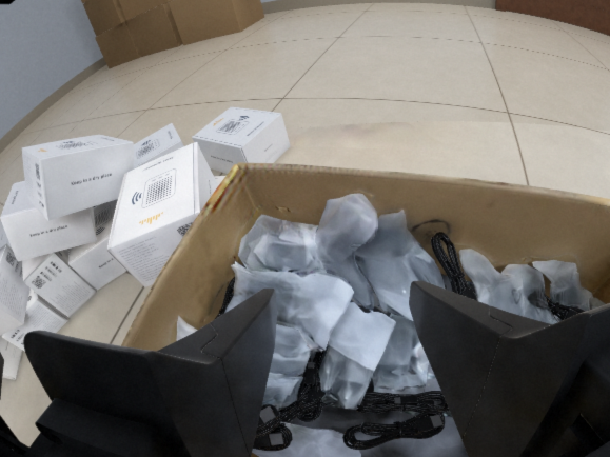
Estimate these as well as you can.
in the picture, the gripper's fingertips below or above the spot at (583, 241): below
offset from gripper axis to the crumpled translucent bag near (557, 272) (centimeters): 27.9 to the right / 7.8 down
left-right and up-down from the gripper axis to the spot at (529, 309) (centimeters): 23.9 to the right / 11.8 down
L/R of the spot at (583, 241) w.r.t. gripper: right
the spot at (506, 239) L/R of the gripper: right
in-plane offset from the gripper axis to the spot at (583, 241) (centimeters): 28.7 to the right / 3.3 down
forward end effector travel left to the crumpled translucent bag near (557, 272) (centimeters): 15.9
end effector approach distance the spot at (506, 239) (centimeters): 17.7
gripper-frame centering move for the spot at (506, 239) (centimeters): 19.9 to the right / 4.0 down
